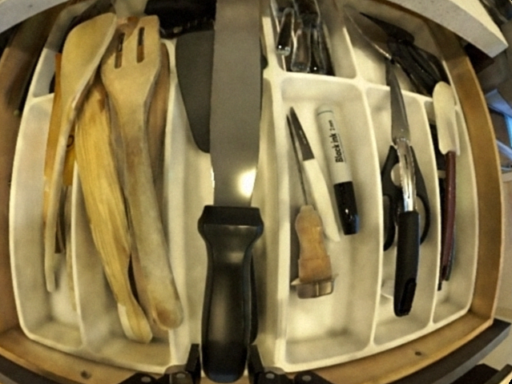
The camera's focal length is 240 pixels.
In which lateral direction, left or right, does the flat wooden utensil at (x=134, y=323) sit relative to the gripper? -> Left
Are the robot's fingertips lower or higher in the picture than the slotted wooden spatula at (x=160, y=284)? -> Lower
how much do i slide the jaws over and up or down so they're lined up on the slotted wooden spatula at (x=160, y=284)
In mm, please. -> Left: 48mm; up: 50mm
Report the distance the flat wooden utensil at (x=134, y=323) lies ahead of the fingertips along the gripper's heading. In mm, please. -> 61mm
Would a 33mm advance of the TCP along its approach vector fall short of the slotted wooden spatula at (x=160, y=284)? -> Nope
